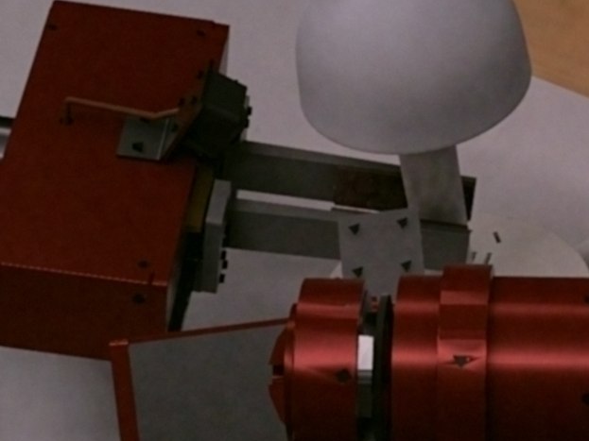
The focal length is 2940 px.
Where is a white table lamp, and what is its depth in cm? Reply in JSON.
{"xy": [423, 25], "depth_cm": 106.1}
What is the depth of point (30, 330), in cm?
109.9
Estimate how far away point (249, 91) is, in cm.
138.6
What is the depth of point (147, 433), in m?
0.901
